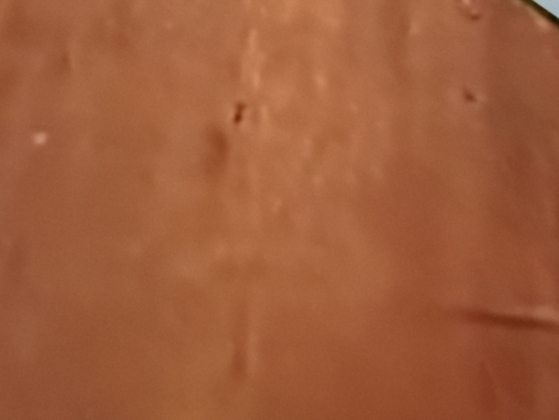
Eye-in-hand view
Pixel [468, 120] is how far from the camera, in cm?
12.2 centimeters.

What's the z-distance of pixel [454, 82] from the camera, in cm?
12.5 centimeters.

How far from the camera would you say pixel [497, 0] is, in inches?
5.2 inches.

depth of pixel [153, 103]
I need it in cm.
12.8 centimeters.

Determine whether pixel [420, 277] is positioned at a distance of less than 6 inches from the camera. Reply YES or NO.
YES.

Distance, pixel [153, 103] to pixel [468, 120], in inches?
4.0 inches.

